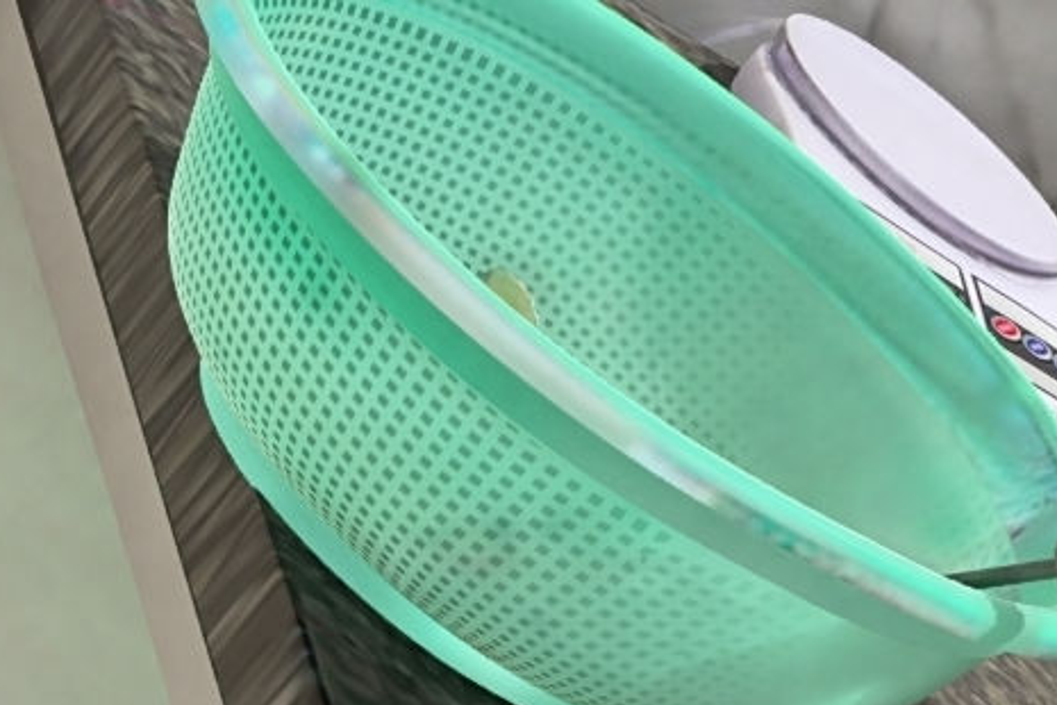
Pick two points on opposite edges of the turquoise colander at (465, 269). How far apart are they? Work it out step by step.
Physical size ≈ 24.2 cm
Opposite edges: (209, 42), (938, 691)
Size in the image = sqrt((938 - 209)^2 + (691 - 42)^2) = 976 px
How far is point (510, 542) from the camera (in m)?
1.088
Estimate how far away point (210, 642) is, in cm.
113.5
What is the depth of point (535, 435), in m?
1.067
